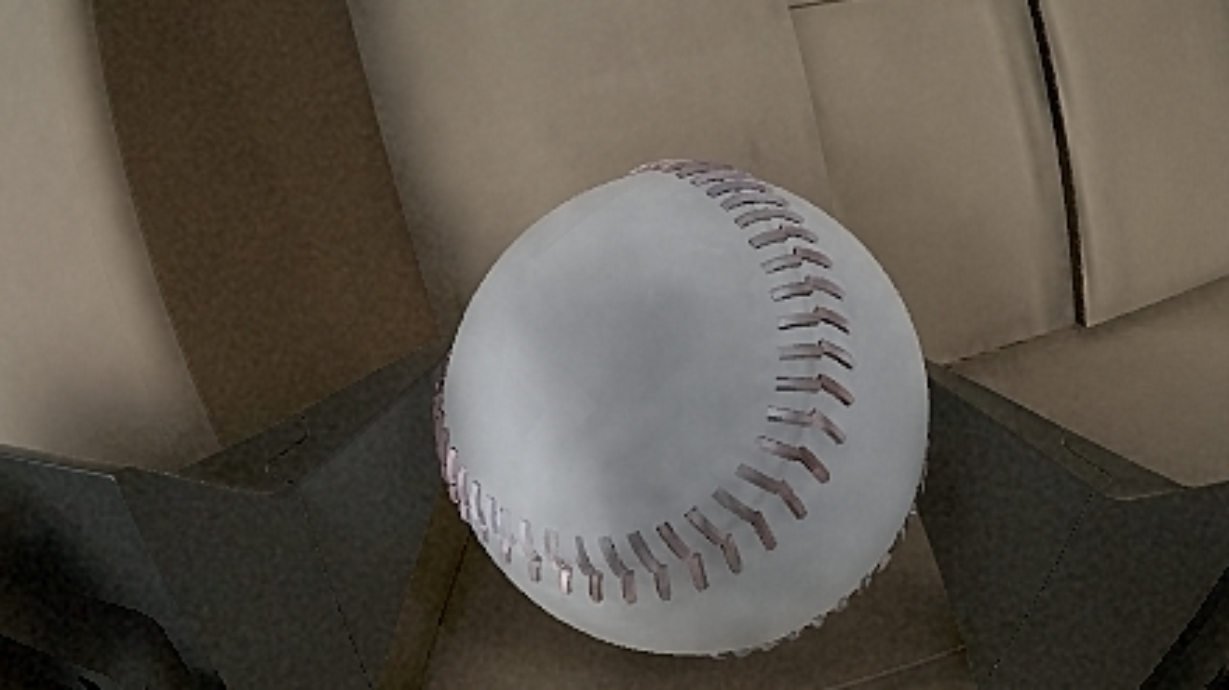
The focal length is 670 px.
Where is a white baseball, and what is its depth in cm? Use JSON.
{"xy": [682, 331], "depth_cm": 6.8}
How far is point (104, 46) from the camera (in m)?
0.060
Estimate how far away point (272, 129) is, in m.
0.100
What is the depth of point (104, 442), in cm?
6.7
